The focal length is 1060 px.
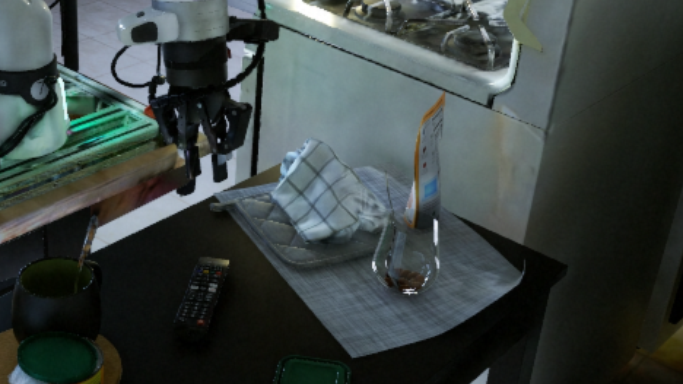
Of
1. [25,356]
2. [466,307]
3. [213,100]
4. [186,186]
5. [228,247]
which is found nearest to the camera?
[25,356]

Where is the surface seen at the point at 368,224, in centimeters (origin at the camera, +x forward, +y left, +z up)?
(158.8, -4.0, -4.8)

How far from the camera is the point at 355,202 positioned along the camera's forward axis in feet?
5.085

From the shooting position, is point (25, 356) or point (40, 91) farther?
point (40, 91)

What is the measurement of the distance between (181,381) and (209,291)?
0.162 m

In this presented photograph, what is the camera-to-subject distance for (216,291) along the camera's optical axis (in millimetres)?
1402

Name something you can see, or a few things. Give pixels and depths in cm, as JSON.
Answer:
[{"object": "grey pot holder", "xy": [283, 237], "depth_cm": 155.5}, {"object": "flat green lid", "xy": [320, 378], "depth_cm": 129.3}, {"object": "round green lid", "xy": [60, 348], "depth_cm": 118.1}, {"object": "grey woven placemat", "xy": [359, 324], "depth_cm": 140.4}, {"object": "white checkered cloth", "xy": [323, 213], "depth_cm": 155.7}]

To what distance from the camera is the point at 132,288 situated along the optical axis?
1426mm

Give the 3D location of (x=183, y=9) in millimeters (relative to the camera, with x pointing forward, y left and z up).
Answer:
(1188, 179, 206)

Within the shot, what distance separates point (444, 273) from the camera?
5.024ft

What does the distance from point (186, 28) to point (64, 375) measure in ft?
1.340

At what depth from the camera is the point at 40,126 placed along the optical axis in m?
1.616

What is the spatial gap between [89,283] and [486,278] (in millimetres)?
586

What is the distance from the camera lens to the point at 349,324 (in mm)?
1401

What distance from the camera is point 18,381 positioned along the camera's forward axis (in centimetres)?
114.1

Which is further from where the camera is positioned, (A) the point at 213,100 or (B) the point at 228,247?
(B) the point at 228,247

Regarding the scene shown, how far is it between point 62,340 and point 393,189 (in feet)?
2.291

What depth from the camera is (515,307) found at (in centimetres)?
147.8
